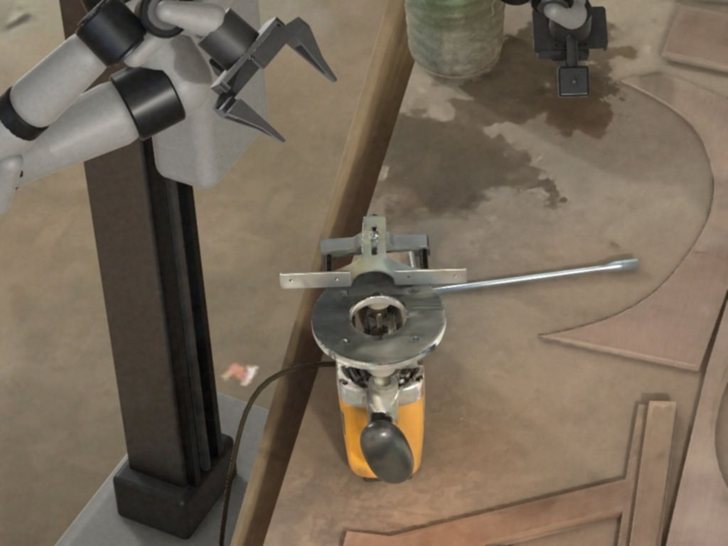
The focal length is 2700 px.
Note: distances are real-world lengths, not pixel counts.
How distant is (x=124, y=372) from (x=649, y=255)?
0.800 metres

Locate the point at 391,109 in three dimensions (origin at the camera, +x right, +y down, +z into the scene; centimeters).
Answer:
(4.0, -23.9, 395.3)

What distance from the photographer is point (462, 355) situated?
3521mm

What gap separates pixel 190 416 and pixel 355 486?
631 millimetres

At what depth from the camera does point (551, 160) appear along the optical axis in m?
3.801

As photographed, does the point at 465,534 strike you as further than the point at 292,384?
No

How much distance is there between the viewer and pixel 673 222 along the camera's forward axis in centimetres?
369.3

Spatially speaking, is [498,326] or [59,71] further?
[498,326]

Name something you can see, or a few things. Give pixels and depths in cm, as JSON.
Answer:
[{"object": "brown curved wooden offcut", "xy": [655, 331], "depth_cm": 353.0}]

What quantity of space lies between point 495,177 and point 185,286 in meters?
0.461

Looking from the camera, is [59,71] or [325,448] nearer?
[59,71]

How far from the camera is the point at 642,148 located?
12.500ft

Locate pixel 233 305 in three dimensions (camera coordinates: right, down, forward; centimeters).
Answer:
(-22.9, 5.7, 474.5)

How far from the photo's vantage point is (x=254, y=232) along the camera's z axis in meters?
4.885

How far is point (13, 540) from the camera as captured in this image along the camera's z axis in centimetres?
436.1

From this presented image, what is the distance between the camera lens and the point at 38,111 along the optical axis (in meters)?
3.064

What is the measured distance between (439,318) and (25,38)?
7.600ft

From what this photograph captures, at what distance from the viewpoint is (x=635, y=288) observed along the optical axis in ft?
11.814
